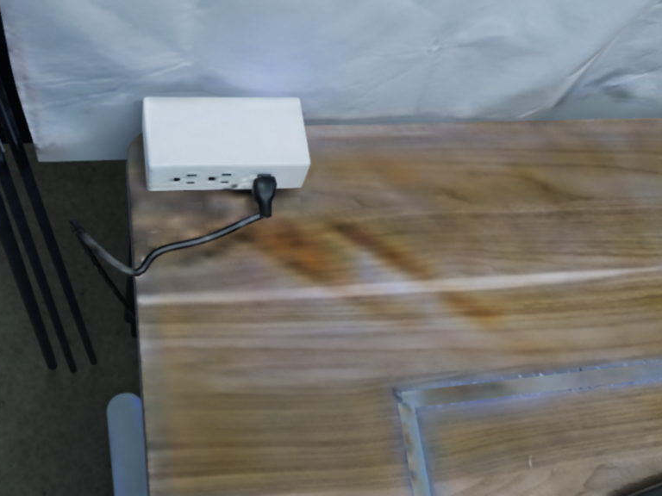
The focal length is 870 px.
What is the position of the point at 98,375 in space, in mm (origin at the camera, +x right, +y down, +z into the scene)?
(-417, 228, 1540)

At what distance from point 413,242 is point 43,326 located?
745 mm

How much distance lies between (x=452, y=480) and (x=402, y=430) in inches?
2.23

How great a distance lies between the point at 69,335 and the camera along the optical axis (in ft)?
5.105

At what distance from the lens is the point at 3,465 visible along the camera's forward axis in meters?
1.441

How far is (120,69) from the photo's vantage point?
710mm

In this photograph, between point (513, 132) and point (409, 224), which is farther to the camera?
point (513, 132)

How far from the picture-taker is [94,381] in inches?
60.40

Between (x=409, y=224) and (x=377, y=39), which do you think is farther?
(x=409, y=224)

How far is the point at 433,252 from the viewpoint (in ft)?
2.627

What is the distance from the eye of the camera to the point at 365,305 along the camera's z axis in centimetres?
76.3

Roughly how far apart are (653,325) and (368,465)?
31.4 cm

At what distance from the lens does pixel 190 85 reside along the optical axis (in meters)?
0.762

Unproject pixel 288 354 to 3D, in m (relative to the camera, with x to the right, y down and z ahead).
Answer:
(-0.036, 0.089, 0.727)

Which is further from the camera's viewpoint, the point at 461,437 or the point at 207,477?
the point at 461,437

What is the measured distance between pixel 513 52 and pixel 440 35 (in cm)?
7.7

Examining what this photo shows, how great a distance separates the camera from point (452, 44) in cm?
76.2
